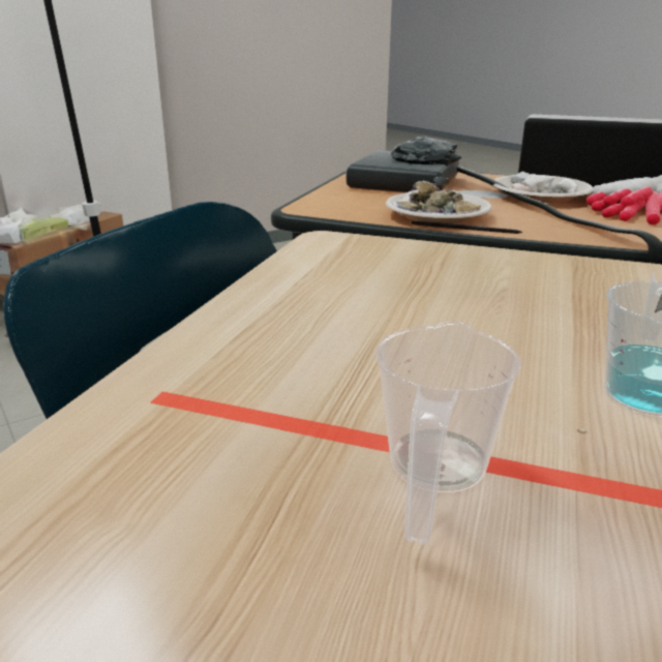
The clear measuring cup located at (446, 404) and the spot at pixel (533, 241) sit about 63.0 centimeters from each other.
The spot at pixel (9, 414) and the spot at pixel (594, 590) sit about 190.2 centimeters from each other.
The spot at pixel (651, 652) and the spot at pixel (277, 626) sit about 18.8 centimeters from each other.
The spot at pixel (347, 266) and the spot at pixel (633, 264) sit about 39.3 centimeters from each other.
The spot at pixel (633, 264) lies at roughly 86.2 centimeters from the camera.
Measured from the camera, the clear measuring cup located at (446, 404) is 37.7 centimeters away.
